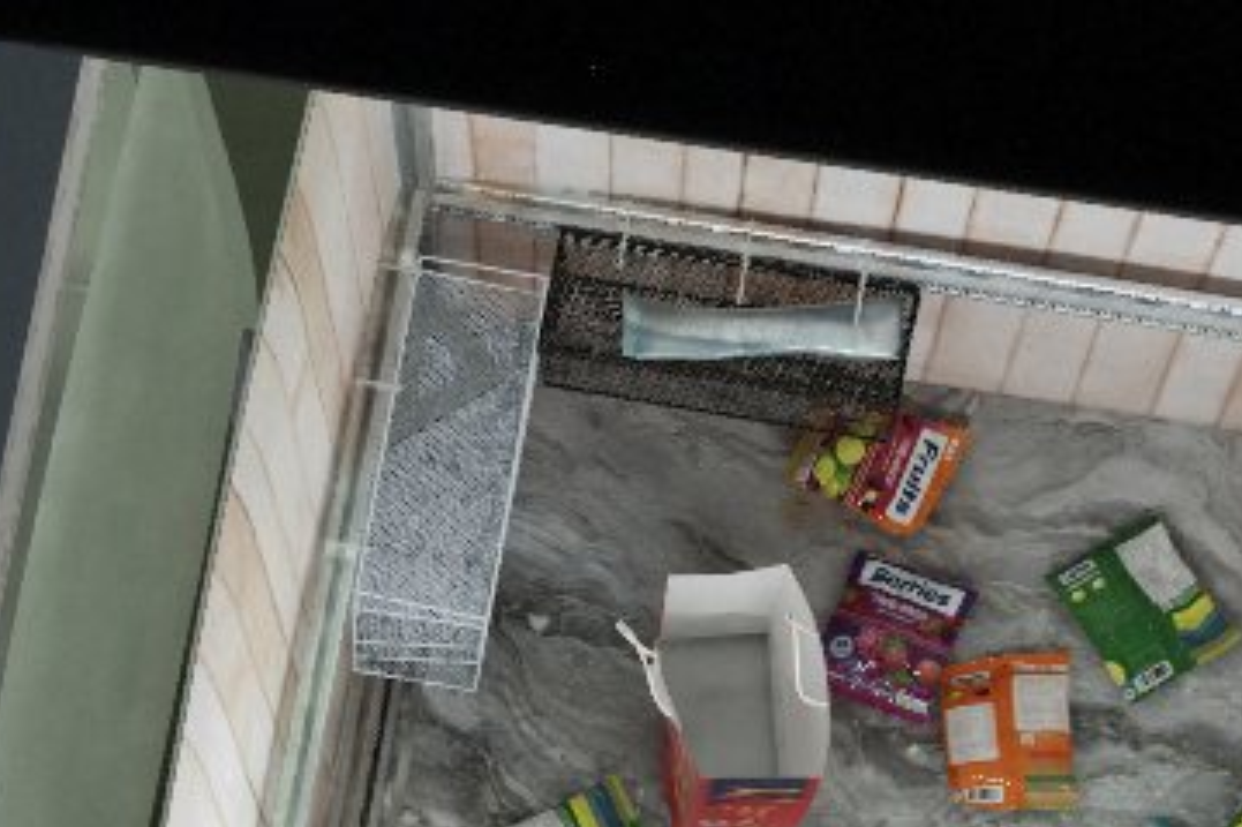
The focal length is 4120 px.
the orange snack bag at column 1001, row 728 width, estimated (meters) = 0.12
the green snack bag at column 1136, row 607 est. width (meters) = 0.12
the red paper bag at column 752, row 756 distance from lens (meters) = 4.00
